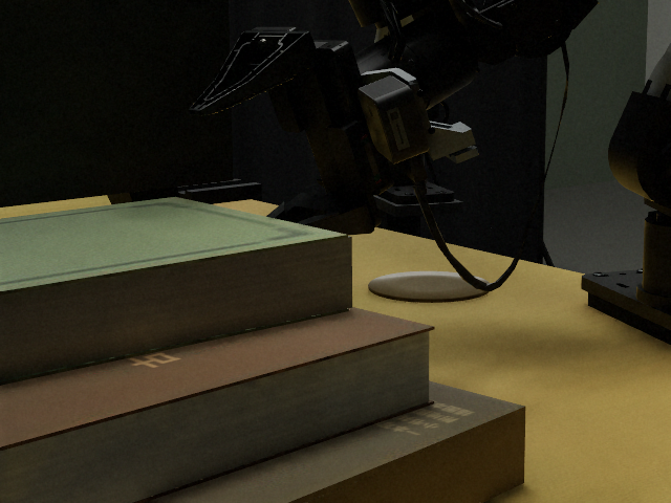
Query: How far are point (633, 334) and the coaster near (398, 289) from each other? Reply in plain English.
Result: Somewhere around 20.9 centimetres.
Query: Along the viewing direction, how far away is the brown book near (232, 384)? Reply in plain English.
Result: Maybe 53.1 centimetres.
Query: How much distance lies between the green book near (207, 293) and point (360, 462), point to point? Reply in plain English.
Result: I get 11.1 centimetres.
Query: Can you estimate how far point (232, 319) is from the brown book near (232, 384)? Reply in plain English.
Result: About 7.6 centimetres, straight-line.
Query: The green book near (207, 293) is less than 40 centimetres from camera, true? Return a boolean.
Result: false
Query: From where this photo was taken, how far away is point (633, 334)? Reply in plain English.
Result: Depth: 90.1 centimetres.
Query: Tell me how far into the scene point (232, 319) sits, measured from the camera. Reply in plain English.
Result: 60.4 centimetres or so.
